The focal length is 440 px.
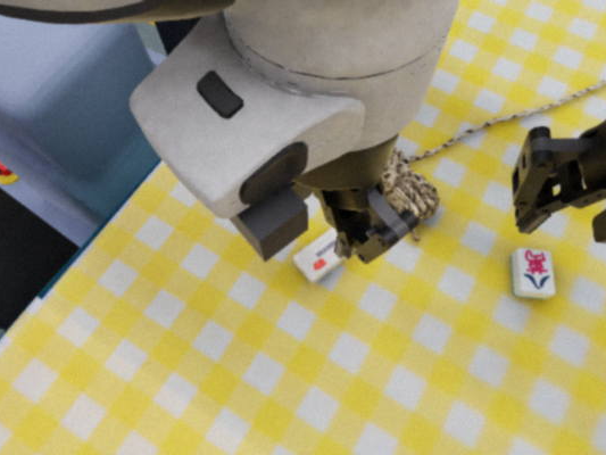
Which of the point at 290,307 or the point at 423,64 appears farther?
the point at 290,307

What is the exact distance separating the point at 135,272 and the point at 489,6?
1.744 feet

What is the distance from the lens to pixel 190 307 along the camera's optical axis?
41.5 cm

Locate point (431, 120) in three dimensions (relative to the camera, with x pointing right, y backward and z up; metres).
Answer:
(0.144, -0.497, 0.120)

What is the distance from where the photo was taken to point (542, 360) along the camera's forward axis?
392mm

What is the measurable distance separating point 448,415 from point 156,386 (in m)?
0.252

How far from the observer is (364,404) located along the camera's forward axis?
38.0cm

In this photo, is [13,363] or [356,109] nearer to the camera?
[356,109]

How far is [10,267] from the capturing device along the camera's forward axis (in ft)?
1.798

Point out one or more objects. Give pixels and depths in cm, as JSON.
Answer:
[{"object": "rope coil", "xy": [405, 180], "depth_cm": 42.2}]

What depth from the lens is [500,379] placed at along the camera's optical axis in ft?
1.268

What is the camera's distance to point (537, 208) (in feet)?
1.001

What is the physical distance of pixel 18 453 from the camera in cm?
36.7

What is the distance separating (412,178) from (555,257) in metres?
0.161

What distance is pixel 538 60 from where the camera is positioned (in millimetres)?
528

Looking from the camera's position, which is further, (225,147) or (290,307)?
(290,307)

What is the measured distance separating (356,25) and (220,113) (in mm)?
59

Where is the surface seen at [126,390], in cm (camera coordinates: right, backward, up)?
(-15.3, -38.7, -14.2)
